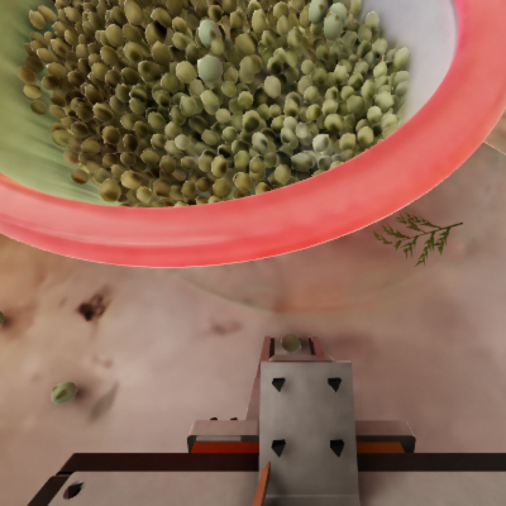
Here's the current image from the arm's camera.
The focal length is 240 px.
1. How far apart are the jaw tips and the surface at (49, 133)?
Estimated at 0.248 m.
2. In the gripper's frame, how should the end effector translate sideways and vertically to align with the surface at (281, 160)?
The in-plane displacement from the gripper axis to the surface at (281, 160) amounts to 0.007 m to the left and 0.129 m up.
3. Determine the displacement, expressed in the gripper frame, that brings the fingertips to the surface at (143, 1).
Estimate: 0.097 m to the left, 0.229 m up and 0.036 m forward.
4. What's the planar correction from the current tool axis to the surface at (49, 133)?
In gripper coordinates, pointing the fingers straight at the surface at (49, 133) calls for a shift of 0.188 m to the left and 0.153 m up.
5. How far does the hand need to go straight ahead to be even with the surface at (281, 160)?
It's 0.020 m.
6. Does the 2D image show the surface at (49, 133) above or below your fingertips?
In the 2D image, the surface at (49, 133) is above the fingertips.
